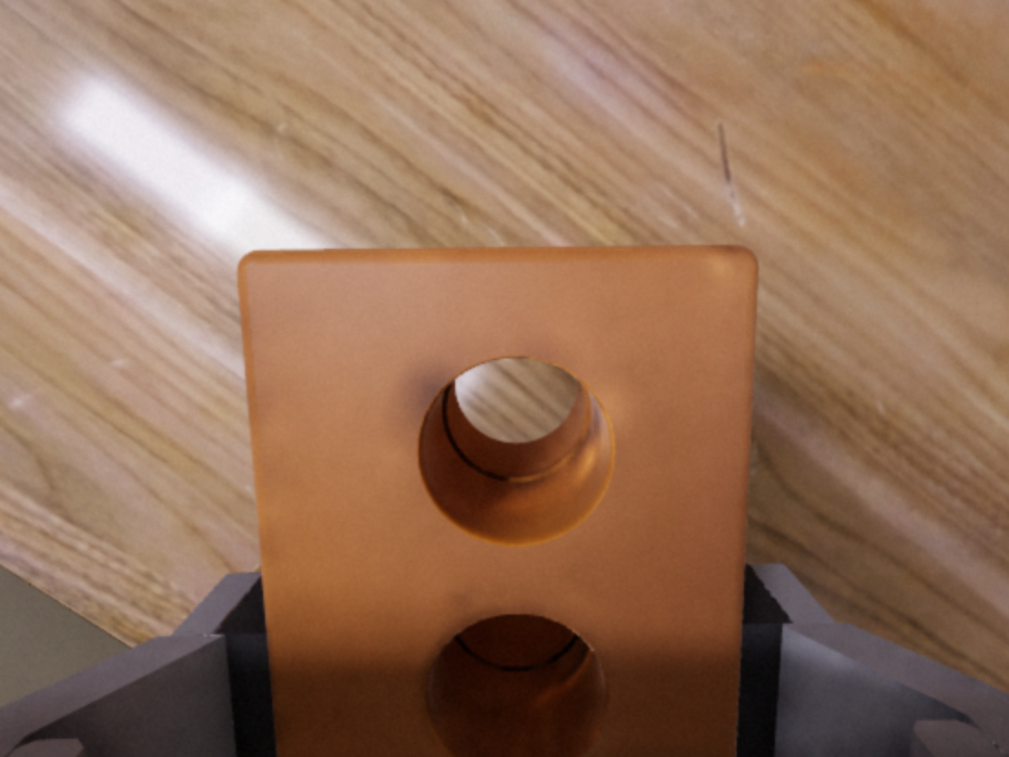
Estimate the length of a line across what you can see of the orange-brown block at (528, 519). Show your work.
Physical span: about 5.2 cm
Endpoints: (257, 522), (747, 517)
Apparent span = sqrt((747 - 257)^2 + (522 - 517)^2) = 490 px
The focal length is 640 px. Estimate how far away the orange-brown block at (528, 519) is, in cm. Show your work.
Depth = focal length * physical span / apparent span = 640 * 5.2 / 490 = 6.8 cm
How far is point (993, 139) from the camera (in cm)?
24.1
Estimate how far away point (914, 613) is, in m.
0.26
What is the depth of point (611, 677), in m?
0.07
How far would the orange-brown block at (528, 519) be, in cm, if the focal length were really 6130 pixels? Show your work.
Depth = focal length * physical span / apparent span = 6130 * 5.2 / 490 = 65.1 cm
